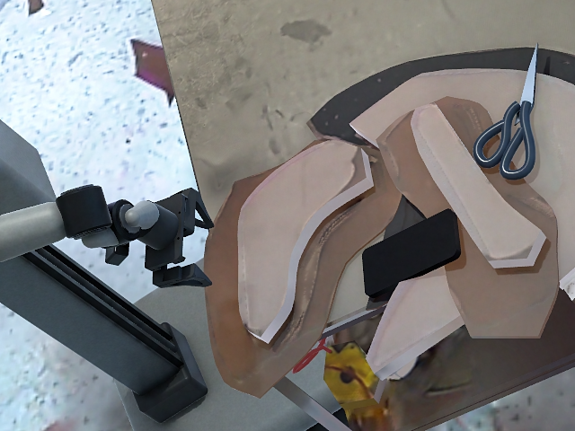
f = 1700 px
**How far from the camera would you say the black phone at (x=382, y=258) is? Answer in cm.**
245 cm

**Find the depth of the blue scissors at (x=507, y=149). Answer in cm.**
240 cm

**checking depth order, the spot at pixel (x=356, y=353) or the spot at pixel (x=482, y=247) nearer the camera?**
the spot at pixel (x=482, y=247)

